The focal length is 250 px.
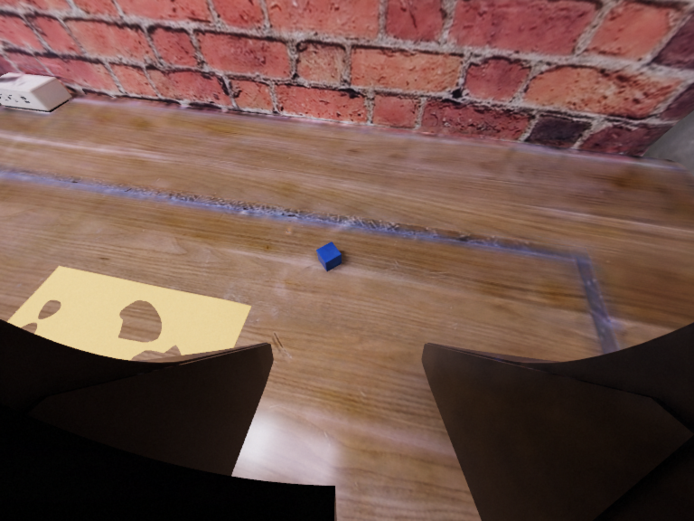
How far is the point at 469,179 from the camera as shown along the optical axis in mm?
439

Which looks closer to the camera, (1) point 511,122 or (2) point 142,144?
(1) point 511,122

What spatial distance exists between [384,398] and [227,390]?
0.756ft

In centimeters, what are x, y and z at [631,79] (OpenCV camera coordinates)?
(43.0, -27.4, 37.6)

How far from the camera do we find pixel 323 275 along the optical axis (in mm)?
345

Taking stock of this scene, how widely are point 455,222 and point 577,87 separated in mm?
299

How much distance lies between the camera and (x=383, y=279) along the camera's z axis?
0.341 meters

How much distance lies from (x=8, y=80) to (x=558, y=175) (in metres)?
1.194

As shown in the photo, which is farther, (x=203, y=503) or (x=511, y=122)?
(x=511, y=122)

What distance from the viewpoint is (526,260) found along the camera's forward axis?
13.81 inches

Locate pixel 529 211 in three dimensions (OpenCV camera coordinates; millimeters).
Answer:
(292, -79, 398)

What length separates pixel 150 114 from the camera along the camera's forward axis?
0.573 meters

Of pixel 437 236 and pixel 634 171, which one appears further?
pixel 634 171

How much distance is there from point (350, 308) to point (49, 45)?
883mm

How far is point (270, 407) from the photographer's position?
264 mm

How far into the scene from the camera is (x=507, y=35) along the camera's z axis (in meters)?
0.373

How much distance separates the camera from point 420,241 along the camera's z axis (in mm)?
371
